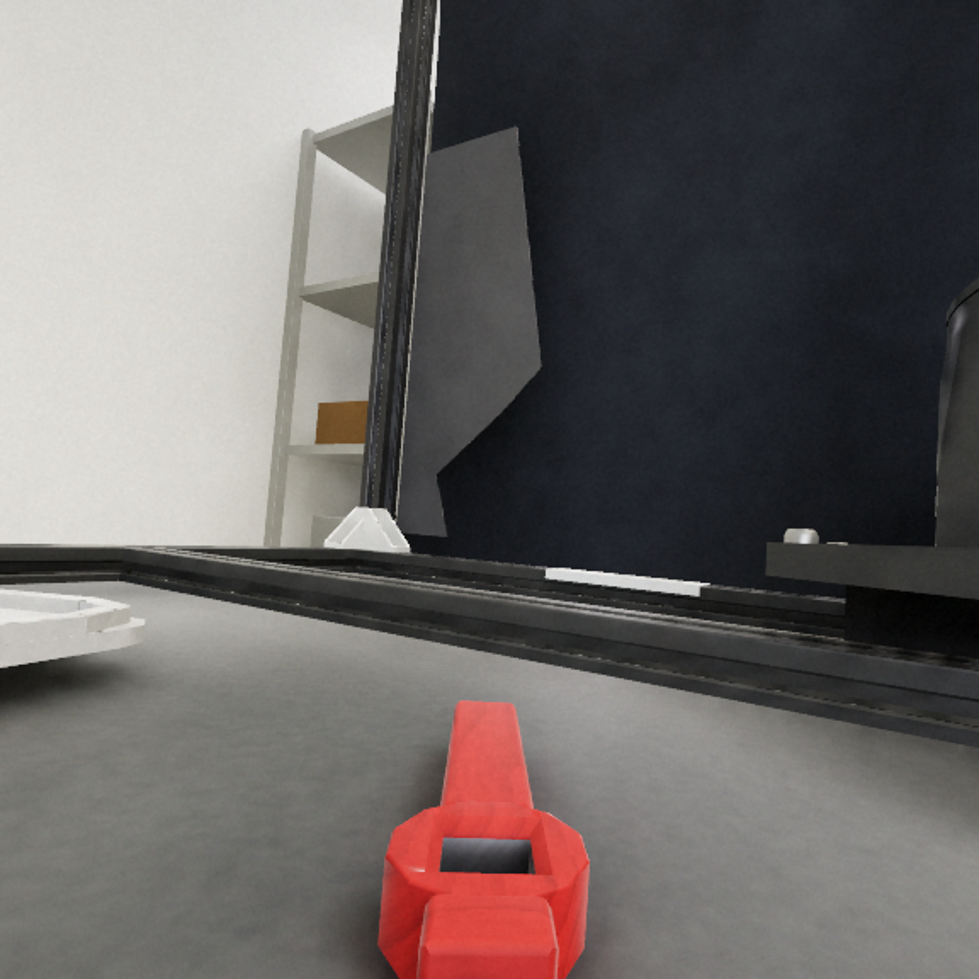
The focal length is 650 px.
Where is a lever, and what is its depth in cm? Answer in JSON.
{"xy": [495, 884], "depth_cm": 5.8}
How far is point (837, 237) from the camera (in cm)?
37.5
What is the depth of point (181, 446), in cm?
149.2
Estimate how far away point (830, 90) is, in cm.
38.2
